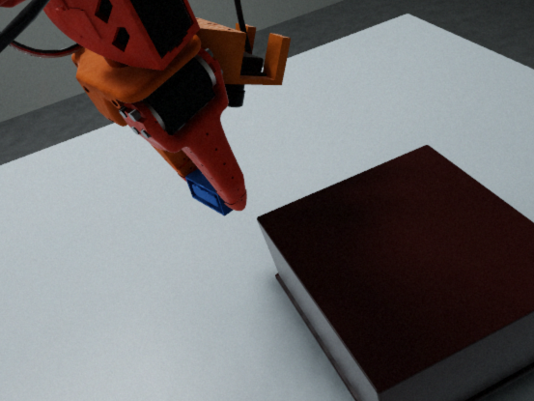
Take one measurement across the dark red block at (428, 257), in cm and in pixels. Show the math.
Physical span ~ 13.8 cm
Edge pixels: (377, 166), (501, 388)
Span in the image = sqrt((501 - 377)**2 + (388 - 166)**2) = 254 px
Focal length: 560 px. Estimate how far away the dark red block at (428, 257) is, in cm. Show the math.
Distance = focal length * physical span / span in the image = 560 * 13.8 / 254 = 30.4 cm
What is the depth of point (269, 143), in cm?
47.7
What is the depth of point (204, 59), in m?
0.262
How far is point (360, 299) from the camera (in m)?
0.263
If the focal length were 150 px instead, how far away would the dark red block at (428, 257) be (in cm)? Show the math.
Distance = focal length * physical span / span in the image = 150 * 13.8 / 254 = 8.1 cm
